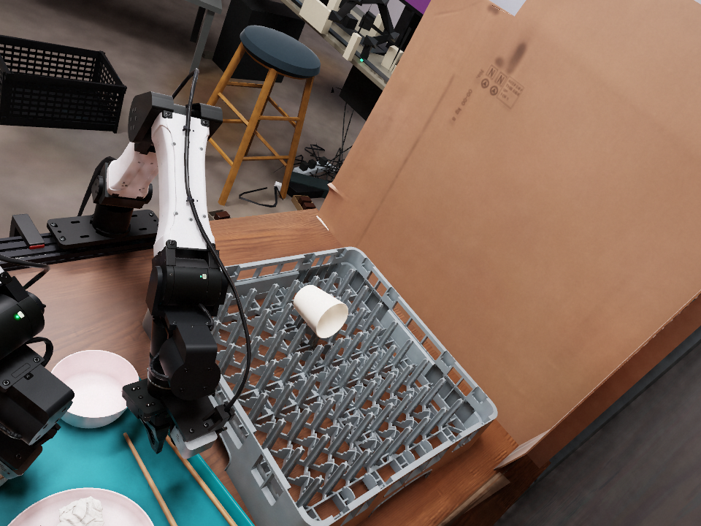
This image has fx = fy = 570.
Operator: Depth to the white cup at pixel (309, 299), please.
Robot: 103.9 centimeters.
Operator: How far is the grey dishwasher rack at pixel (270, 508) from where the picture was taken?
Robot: 81.0 centimeters.
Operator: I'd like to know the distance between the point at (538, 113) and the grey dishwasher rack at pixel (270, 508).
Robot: 82.9 centimeters.
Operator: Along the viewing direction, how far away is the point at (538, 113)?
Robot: 106.2 centimeters.
